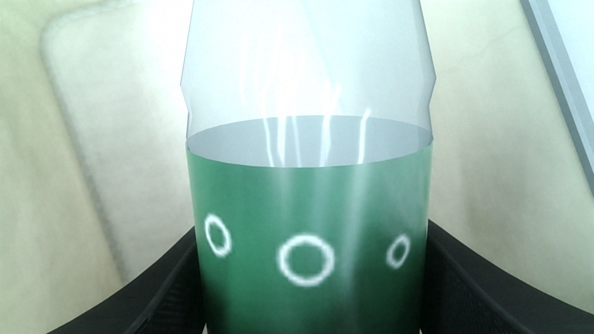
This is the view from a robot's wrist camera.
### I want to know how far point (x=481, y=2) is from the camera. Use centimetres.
~15.5 centimetres

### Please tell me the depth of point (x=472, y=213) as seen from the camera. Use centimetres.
~20.7 centimetres

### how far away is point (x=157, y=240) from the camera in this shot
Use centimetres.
~30.2 centimetres

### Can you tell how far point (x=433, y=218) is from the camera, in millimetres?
~248 millimetres

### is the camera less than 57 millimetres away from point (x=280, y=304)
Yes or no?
No

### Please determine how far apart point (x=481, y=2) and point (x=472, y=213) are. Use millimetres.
~109 millimetres

